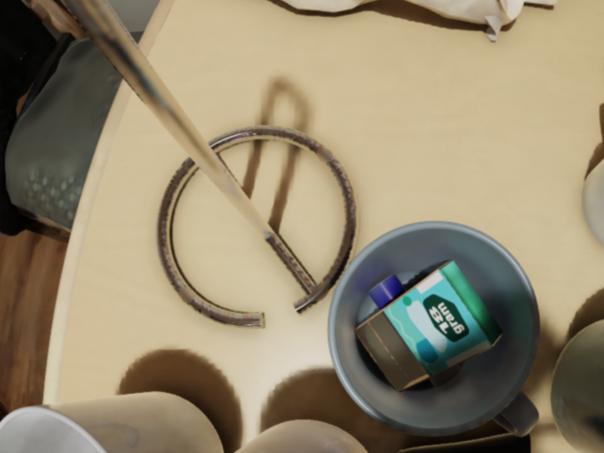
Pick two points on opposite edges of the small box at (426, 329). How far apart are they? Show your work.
True span ≈ 4.4 cm
Edge pixels: (402, 294), (453, 367)
Span in pixels = √((453 − 402)² + (367 − 294)²) = 89 px
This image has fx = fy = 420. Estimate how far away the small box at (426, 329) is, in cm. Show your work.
Distance = focal length × true span ÷ span in pixels = 420 × 4.4 ÷ 89 = 20.8 cm
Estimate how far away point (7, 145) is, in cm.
62.4
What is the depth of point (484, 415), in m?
0.158
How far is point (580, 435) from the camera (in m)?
0.202
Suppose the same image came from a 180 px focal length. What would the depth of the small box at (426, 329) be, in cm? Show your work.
Distance = focal length × true span ÷ span in pixels = 180 × 4.4 ÷ 89 = 8.9 cm
